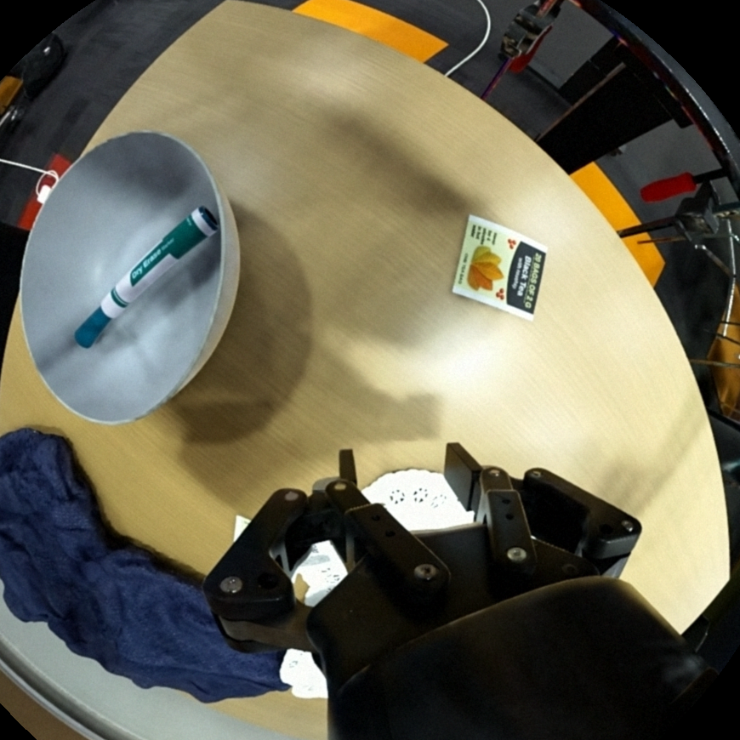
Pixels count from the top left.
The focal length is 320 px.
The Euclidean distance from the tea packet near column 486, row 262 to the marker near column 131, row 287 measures 22.6 cm.
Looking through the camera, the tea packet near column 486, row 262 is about 19.3 cm away.
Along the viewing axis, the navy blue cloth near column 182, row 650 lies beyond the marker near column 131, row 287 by 3.7 cm.
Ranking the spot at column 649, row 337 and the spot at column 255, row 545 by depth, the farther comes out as the spot at column 649, row 337.
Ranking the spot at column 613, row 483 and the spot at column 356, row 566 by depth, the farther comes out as the spot at column 613, row 483.
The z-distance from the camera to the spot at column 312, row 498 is 11.6 cm.
